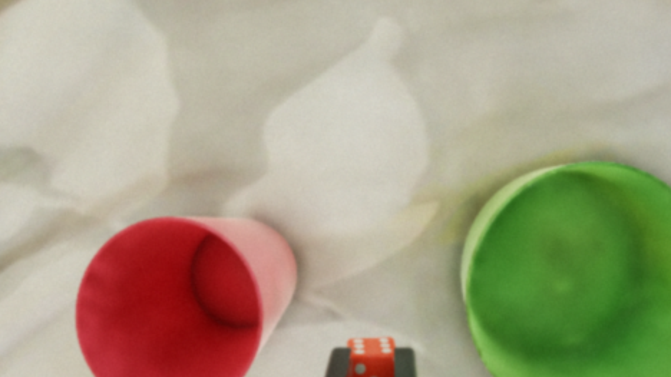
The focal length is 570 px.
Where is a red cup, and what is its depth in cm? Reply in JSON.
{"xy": [175, 307], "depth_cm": 28.0}
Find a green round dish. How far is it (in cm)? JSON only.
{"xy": [552, 293], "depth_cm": 30.5}
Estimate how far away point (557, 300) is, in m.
0.306
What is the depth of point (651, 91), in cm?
29.2
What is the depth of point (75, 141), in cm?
29.9
